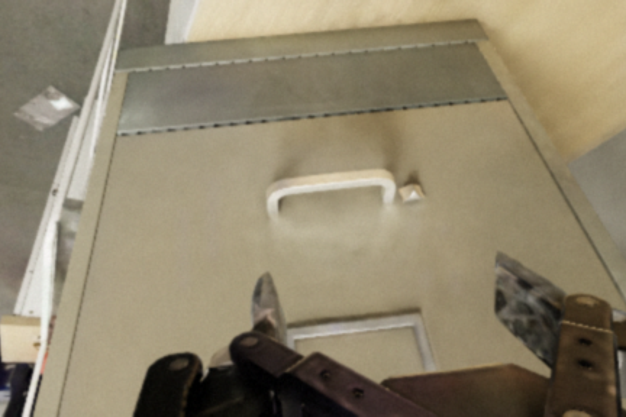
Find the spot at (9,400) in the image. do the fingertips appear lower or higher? higher
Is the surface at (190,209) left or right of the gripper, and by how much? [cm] left: 10.6 centimetres
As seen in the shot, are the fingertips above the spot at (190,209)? no
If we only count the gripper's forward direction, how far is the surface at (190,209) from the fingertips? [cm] ~13.6 centimetres
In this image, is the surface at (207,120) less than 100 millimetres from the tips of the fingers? no
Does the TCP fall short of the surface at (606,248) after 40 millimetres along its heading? yes
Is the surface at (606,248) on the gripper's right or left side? right
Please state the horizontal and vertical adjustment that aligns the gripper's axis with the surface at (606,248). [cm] right: 18.5 centimetres, down: 2.1 centimetres
